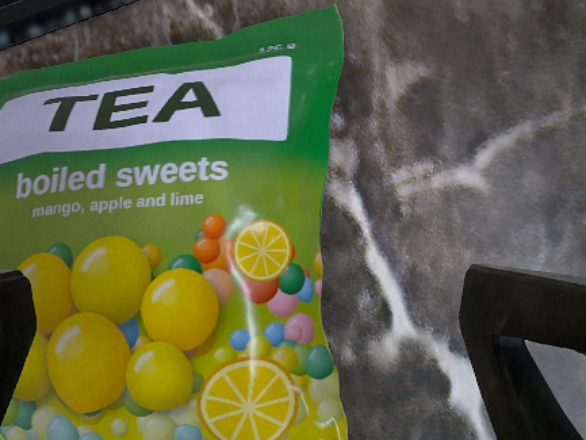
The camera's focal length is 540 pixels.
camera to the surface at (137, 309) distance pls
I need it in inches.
around 5.7 inches
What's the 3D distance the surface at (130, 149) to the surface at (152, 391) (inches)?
around 2.8 inches
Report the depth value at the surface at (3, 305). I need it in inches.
around 3.8 inches
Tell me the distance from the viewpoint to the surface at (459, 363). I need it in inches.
around 7.0 inches
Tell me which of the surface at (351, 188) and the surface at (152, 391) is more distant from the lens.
the surface at (351, 188)
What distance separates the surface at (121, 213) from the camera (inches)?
around 5.9 inches
